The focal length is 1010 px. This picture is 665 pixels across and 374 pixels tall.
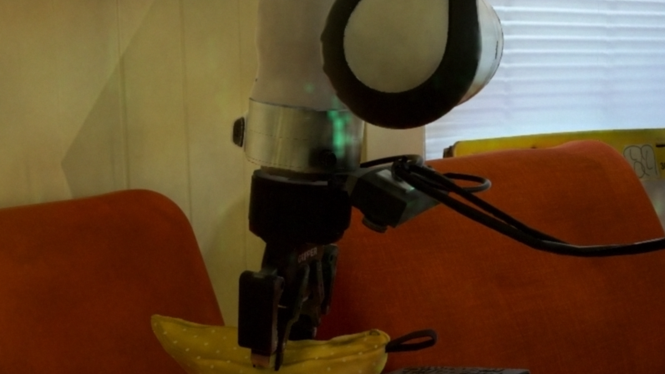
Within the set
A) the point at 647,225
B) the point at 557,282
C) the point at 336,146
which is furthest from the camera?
the point at 647,225

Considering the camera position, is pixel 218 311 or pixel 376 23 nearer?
pixel 376 23

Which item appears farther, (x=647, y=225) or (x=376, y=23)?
(x=647, y=225)

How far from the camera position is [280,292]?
726mm

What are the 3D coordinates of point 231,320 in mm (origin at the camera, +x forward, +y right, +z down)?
(1265, -127, 169)

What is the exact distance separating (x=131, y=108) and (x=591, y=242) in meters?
0.65

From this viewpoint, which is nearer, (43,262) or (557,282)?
(43,262)

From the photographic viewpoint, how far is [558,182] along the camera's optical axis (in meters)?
1.42

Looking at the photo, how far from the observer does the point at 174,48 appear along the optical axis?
1175mm

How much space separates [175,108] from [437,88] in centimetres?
62.5

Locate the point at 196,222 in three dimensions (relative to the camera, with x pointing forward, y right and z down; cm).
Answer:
(121.7, -16.5, 4.3)

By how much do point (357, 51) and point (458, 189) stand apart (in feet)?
0.40

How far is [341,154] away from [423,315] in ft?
1.60

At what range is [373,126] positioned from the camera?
1373 millimetres

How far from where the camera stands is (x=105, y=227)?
103.2cm

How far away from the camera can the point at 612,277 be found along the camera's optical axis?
1.38m

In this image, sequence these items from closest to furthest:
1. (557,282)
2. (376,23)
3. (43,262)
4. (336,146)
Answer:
(376,23), (336,146), (43,262), (557,282)

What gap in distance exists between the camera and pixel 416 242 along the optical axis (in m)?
1.22

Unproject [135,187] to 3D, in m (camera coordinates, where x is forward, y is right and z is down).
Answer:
(1.156, -0.228, 0.000)

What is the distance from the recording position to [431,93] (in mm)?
612

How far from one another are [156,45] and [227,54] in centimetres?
10.1

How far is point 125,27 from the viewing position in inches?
44.53

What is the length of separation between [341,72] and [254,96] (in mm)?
132
